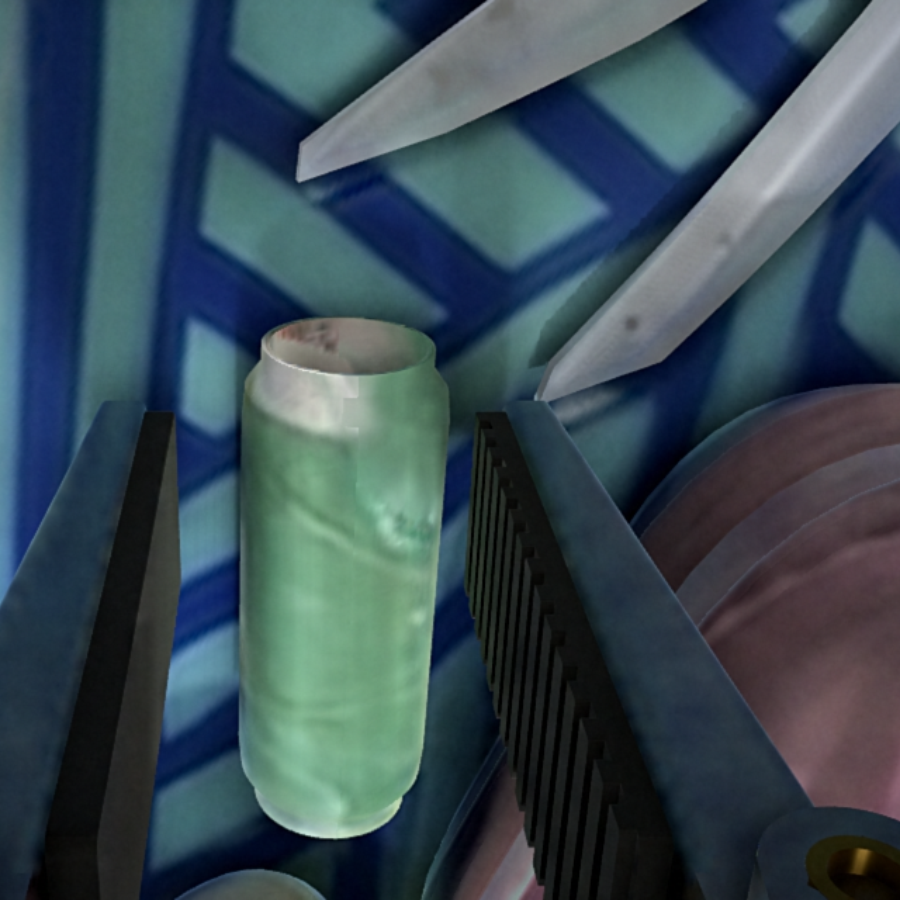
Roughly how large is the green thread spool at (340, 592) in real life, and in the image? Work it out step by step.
Real size ≈ 5.9 cm
Edge pixels: (333, 837), (348, 316)
Size in the image = √((348 − 333)² + (837 − 316)²) = 521 px
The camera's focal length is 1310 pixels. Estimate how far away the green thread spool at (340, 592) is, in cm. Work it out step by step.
Depth = focal length × real size / size in the image = 1310 × 5.9 / 521 = 14.8 cm
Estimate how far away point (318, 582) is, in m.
0.133
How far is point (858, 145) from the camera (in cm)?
13.7
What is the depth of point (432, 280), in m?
0.143
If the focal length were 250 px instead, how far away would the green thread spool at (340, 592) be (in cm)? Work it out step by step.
Depth = focal length × real size / size in the image = 250 × 5.9 / 521 = 2.8 cm
